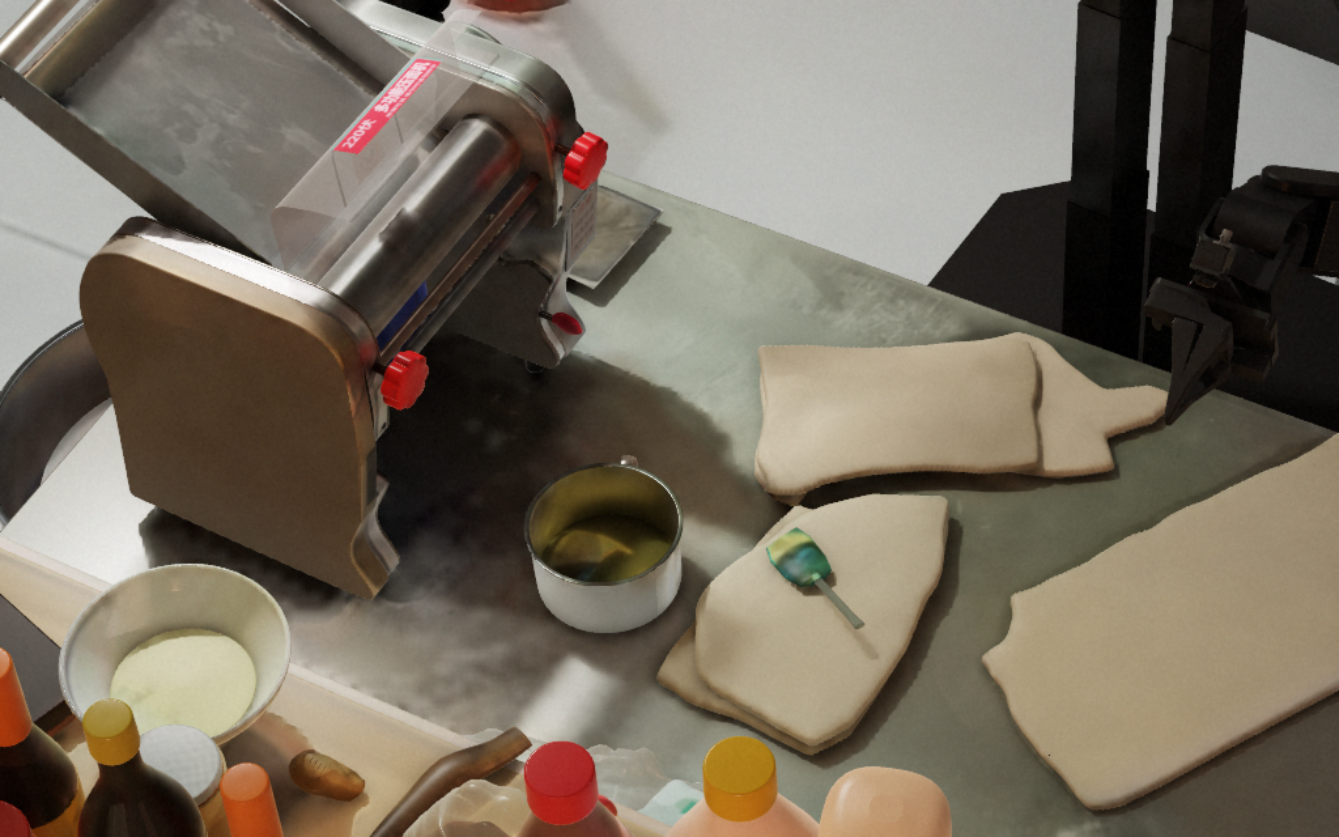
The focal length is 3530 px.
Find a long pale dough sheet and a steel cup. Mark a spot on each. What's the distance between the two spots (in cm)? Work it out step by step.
Long pale dough sheet: pixel (1122, 713), depth ≈ 287.8 cm
Steel cup: pixel (613, 548), depth ≈ 301.7 cm
Difference across the image ≈ 43.6 cm
Depth difference = 301.7 - 287.8 = 13.9 cm
Total distance = √(difference across the image² + depth difference²) = √(43.6² + 13.9²) = 45.8 cm
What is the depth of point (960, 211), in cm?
436.2
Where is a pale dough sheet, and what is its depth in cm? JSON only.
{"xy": [854, 392], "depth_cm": 310.3}
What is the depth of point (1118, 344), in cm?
368.0
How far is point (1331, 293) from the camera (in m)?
3.89
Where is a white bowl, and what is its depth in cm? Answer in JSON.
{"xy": [111, 628], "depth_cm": 255.4}
